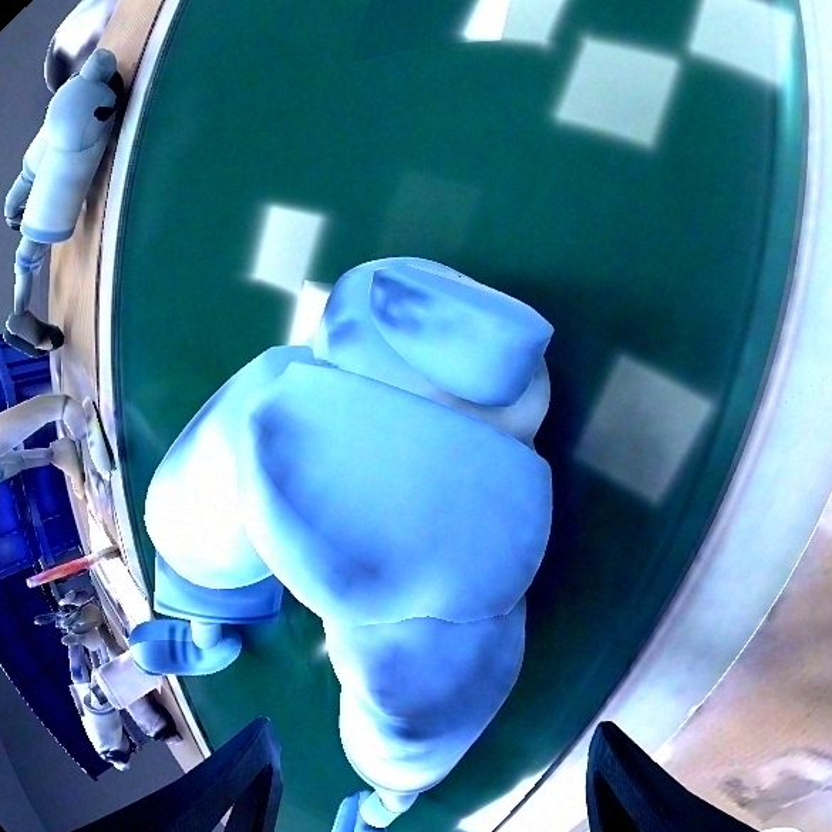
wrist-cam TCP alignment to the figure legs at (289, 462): left: 1.1 inches, up: 2.8 inches
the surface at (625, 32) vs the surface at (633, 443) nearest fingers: the surface at (633, 443)
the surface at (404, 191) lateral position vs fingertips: left: 0.4 inches
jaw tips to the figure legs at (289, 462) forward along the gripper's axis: 0.6 inches
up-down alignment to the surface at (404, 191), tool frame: up: 5.9 inches
